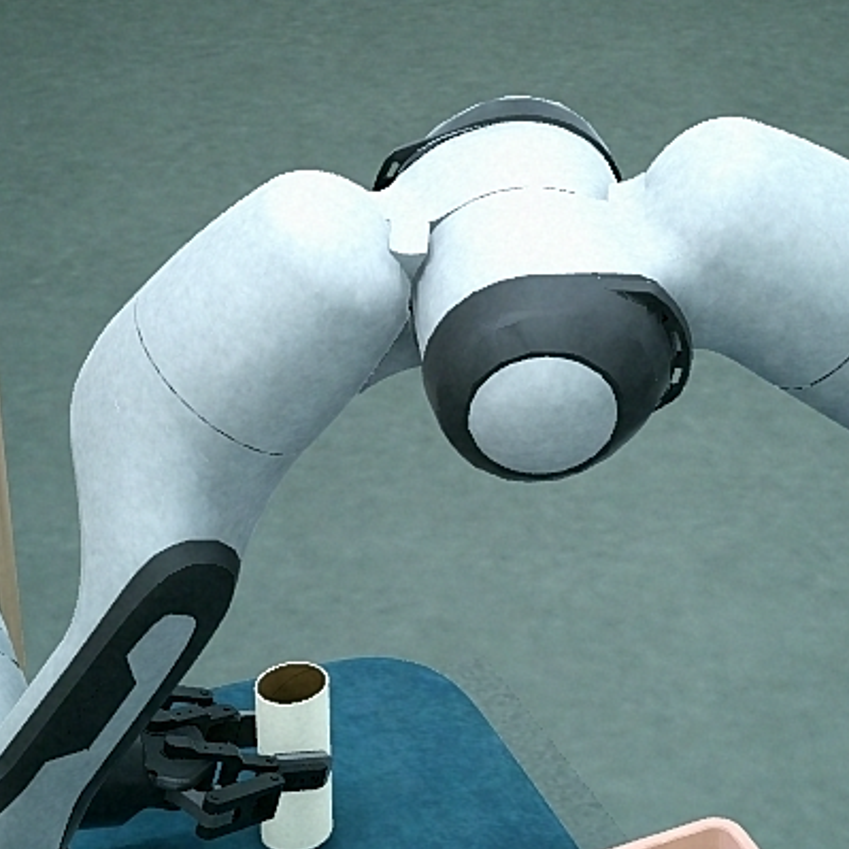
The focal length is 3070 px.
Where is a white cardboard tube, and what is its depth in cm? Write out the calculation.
Pixel: (279, 722)
Endpoints: (292, 661), (292, 753)
Size in the image = 753 - 661 = 92 px
True size: about 5.5 cm
Depth = focal length * true size / size in the image = 3070 * 5.5 / 92 = 183.5 cm
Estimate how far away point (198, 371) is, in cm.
141.7
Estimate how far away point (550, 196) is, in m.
1.412
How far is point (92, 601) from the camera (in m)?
1.460
